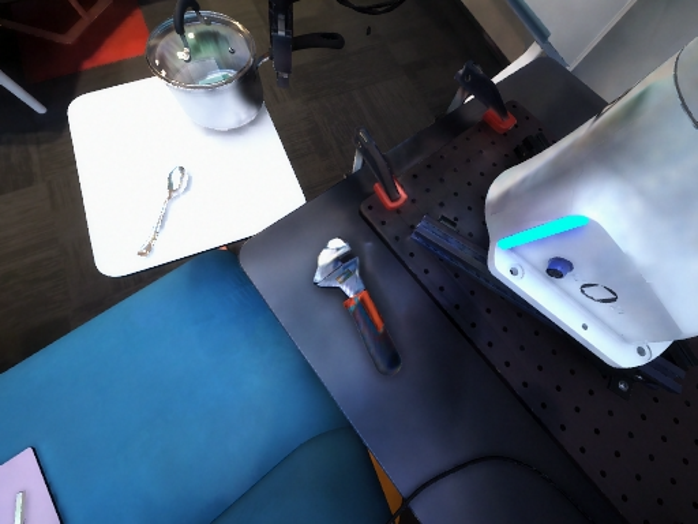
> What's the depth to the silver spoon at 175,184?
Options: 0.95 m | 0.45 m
0.45 m
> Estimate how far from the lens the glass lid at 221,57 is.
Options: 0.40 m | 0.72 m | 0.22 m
0.40 m
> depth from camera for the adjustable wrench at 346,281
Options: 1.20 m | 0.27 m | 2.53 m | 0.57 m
0.27 m
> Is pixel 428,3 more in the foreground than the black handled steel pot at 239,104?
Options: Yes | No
No
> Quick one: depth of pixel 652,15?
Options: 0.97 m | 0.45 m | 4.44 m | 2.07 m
0.97 m
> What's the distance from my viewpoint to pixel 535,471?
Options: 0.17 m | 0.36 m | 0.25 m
0.25 m
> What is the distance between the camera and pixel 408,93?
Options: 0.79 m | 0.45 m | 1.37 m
1.37 m
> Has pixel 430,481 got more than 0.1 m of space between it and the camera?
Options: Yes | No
Yes
